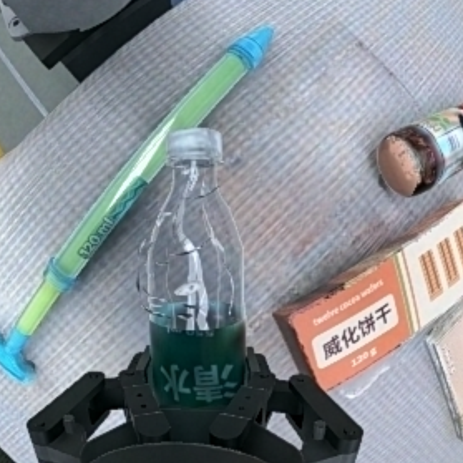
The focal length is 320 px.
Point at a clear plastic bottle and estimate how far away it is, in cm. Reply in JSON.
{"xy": [188, 337], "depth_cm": 15.6}
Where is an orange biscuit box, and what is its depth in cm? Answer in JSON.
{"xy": [319, 346], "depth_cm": 24.1}
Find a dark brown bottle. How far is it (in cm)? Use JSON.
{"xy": [432, 156], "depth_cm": 21.9}
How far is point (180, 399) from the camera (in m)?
0.157
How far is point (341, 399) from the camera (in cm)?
27.4
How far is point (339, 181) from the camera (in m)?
0.279
